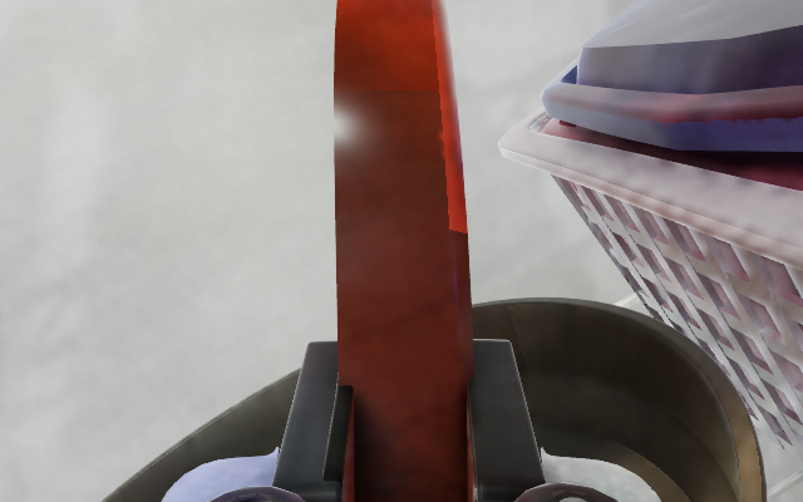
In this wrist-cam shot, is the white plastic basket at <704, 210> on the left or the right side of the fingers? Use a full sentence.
The side of the gripper that the white plastic basket at <704, 210> is on is the right.
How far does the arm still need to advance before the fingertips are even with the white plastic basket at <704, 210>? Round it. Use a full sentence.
The approach-axis offset between the TCP and the white plastic basket at <704, 210> is 1 in.
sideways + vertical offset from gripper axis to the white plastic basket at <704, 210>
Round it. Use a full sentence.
To line the gripper up with the white plastic basket at <704, 210> in its own frame, it should move 2 in right and 1 in up.
